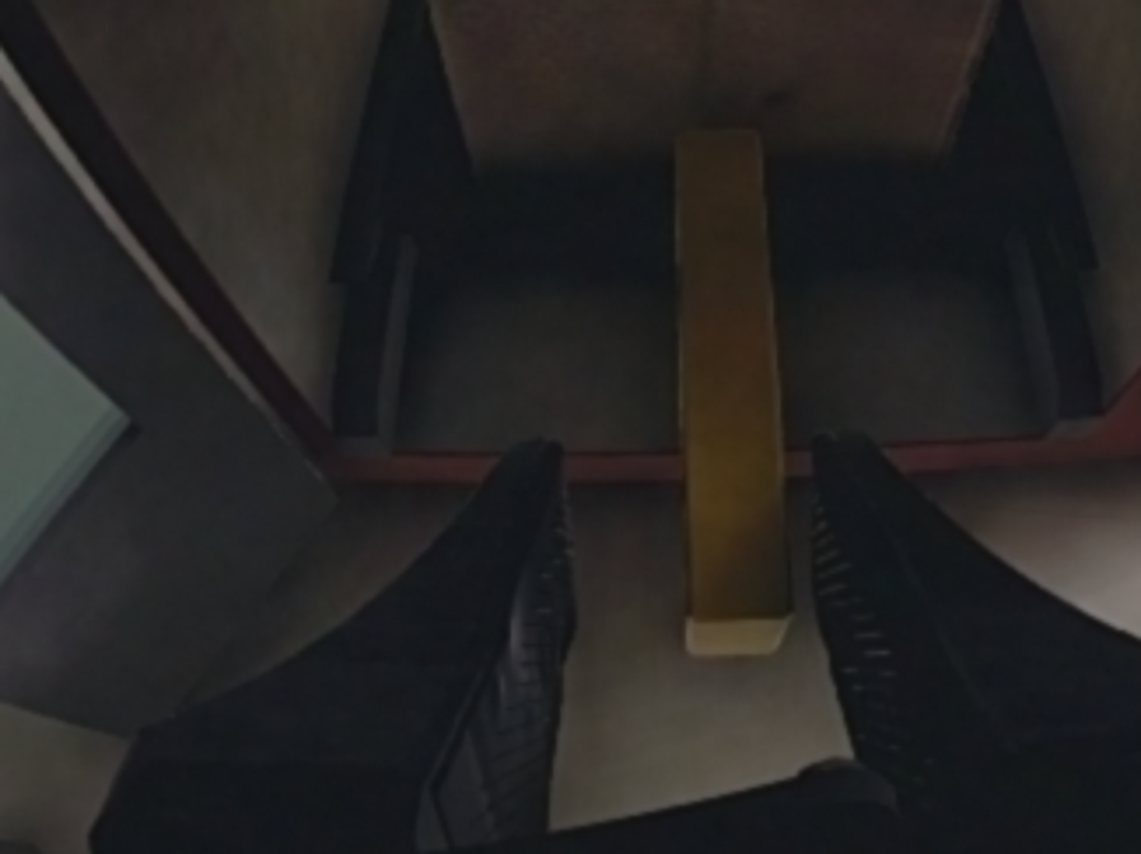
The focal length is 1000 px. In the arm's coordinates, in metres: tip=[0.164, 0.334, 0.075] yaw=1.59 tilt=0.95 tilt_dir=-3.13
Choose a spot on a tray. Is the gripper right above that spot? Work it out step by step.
Tray: pixel (715, 169)
Where the gripper would land: (693, 529)
Gap right in the image ~ 0.006 m
Gap up in the image ~ 0.044 m
Image right, in the arm's axes = (cos(yaw), sin(yaw)) = (cos(1.59), sin(1.59)) = (-0.019, 1.000)
Image up, in the arm's axes = (-sin(yaw), cos(yaw)) = (-1.000, -0.019)
Move = gap right * image right + gap up * image up = 0.006 * (-0.019, 1.000) + 0.044 * (-1.000, -0.019) = (-0.044, 0.005) m
Target = tip + move = (0.164, 0.334) + (-0.044, 0.005) = (0.120, 0.339) m
Length of the move = sqrt((-0.044)**2 + 0.005**2) = 0.044 m
Lined up (within 0.02 m)? 0.044 >= 0.02, so no
